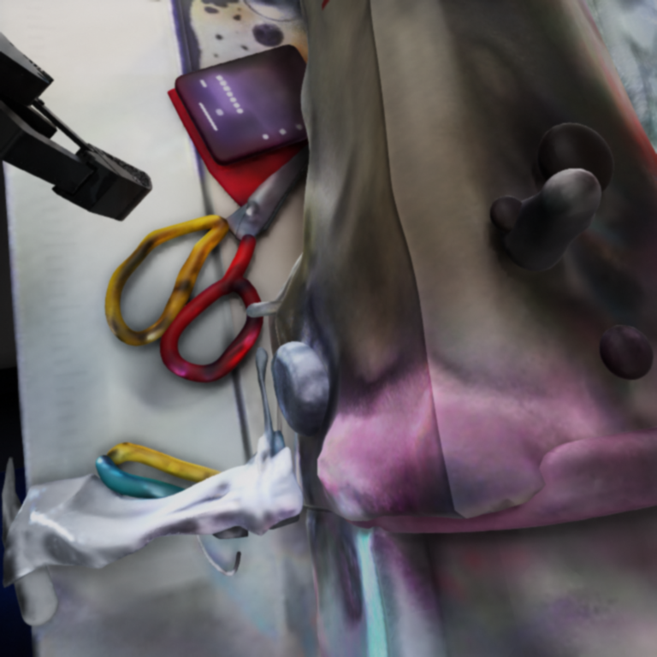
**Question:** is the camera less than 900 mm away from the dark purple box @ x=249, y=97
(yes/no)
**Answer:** Yes

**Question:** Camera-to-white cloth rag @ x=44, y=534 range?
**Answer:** About 317 mm

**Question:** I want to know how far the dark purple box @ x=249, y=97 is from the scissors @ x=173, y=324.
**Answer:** About 217 mm

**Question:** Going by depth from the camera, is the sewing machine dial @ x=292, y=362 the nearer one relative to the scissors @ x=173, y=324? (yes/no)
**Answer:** Yes

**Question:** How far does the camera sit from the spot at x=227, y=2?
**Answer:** About 493 mm

